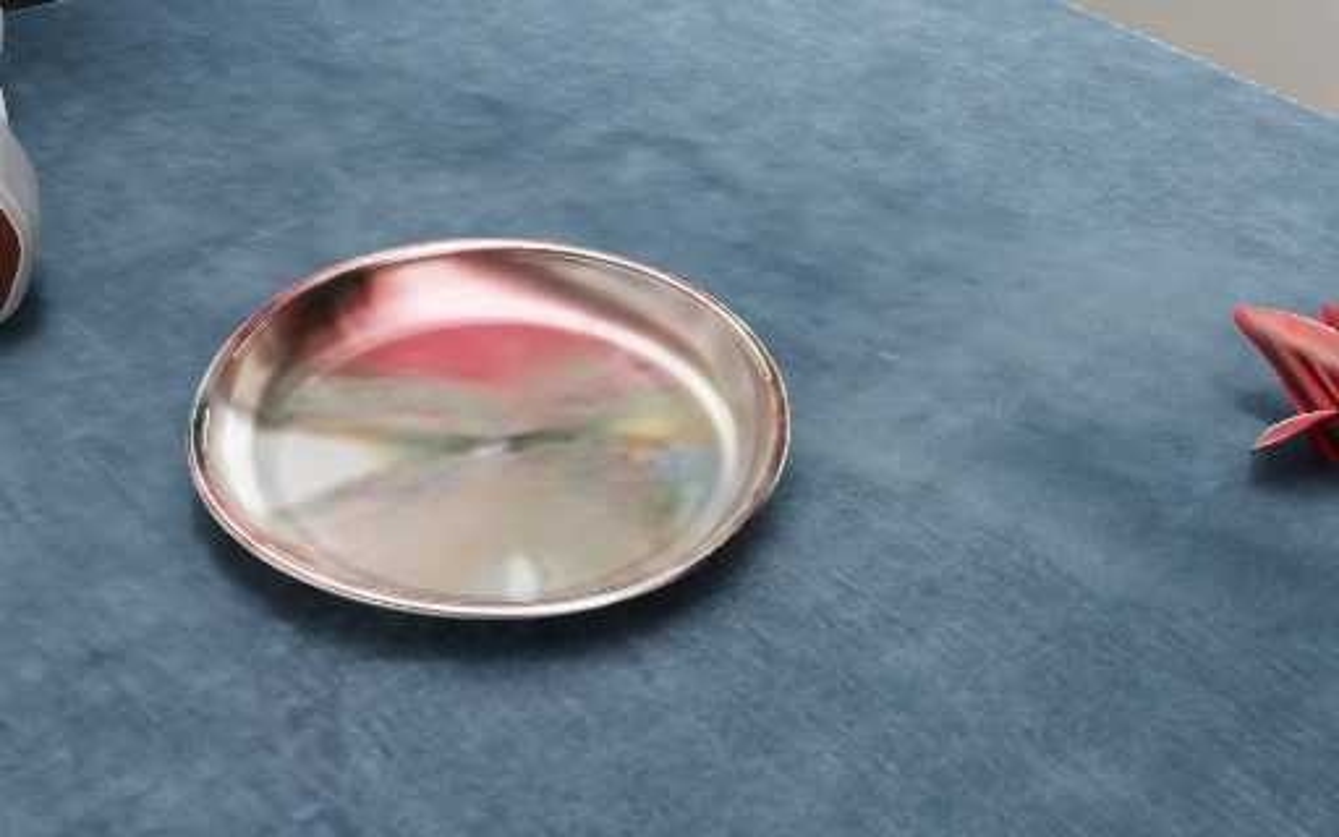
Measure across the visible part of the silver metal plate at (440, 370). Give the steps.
Physical size: about 13.1 cm
Edge pixels: (186, 428), (789, 428)
Size in the image = 789 - 186 = 603 px
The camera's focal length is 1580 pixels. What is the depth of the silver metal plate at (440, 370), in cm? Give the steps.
Depth = focal length * physical size / size in the image = 1580 * 13.1 / 603 = 34.3 cm
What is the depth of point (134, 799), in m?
0.278
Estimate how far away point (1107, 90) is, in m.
0.528
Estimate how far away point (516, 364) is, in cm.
38.5
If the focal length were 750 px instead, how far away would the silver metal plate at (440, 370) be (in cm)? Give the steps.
Depth = focal length * physical size / size in the image = 750 * 13.1 / 603 = 16.3 cm
